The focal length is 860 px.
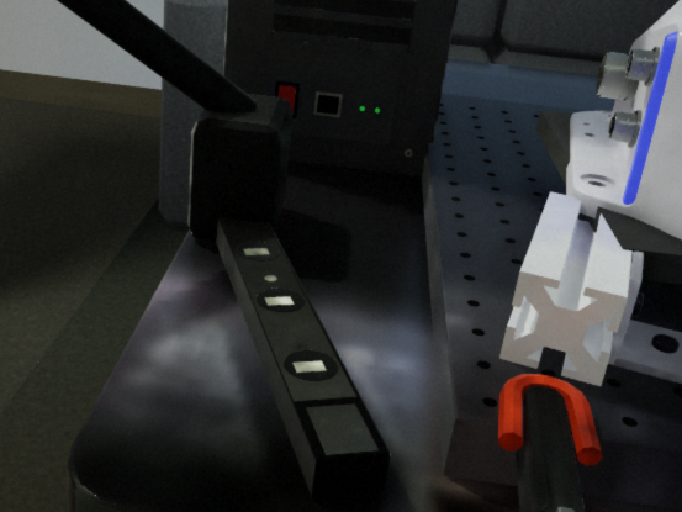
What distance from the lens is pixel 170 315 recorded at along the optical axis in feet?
1.286

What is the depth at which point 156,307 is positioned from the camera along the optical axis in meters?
0.396

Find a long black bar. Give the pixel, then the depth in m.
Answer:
(359,462), 0.292 m

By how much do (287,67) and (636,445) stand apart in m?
0.350

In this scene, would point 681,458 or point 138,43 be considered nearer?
point 681,458

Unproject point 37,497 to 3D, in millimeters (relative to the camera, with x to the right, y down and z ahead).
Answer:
(-461, 368, 1276)

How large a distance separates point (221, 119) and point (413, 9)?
173 millimetres

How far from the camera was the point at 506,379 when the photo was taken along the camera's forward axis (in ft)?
1.081

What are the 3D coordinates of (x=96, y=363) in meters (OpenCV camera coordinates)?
(-0.466, 0.205, 1.612)

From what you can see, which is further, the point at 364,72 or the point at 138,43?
the point at 364,72

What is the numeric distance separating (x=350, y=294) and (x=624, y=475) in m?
0.166

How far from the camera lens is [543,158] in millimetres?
580

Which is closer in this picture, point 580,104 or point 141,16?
point 141,16

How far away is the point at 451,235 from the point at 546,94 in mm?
453

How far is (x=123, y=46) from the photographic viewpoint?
417 mm

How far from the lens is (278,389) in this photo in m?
0.335

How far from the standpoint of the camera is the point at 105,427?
0.314 m

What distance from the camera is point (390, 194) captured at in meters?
0.562
